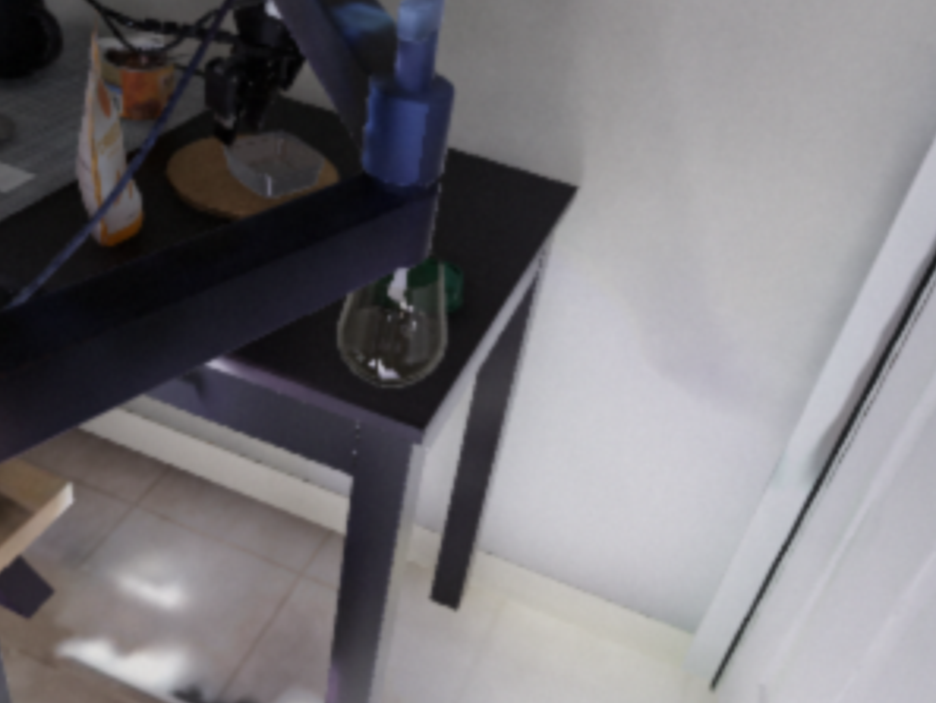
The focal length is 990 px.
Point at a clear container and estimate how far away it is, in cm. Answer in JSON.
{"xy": [253, 156], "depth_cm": 107.8}
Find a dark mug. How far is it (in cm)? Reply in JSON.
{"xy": [4, 20], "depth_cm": 111.7}
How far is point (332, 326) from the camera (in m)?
0.885
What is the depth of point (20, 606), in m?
0.741
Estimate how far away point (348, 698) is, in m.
1.055
